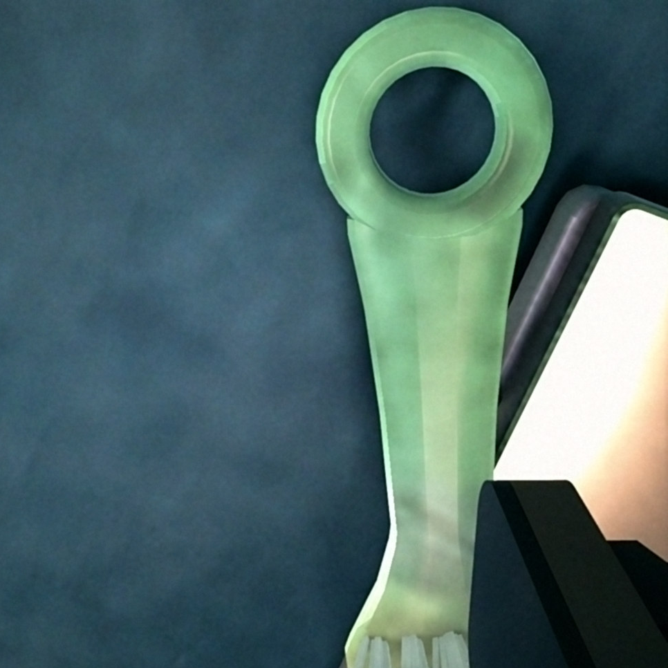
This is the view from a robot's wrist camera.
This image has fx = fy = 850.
[request] What depth does the camera see the green long handled brush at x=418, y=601 at? [centimetres]
[reply] around 14.1 centimetres
[request] would 4.2 centimetres of forward travel leave the gripper short of the point at x=663, y=321
Yes or no?
[reply] yes
[request] How much should the hand move in the plane perpendicular to the gripper's axis to point right at the green long handled brush? [centimetres]
[reply] 2.7 centimetres to the right and 4.3 centimetres down
[request] Please report the distance between the fingertips and the point at x=217, y=95. [centimetres]
[reply] around 8.6 centimetres
[request] In the gripper frame, what is the left/right and up/down move toward the point at x=422, y=108? [centimetres]
[reply] 2.7 centimetres to the right and 3.3 centimetres up
[request] In the wrist camera image, what side-to-side and up-down translation aligns the tool tip with the point at x=663, y=321? [centimetres]
[reply] 6.3 centimetres to the right and 0.4 centimetres up
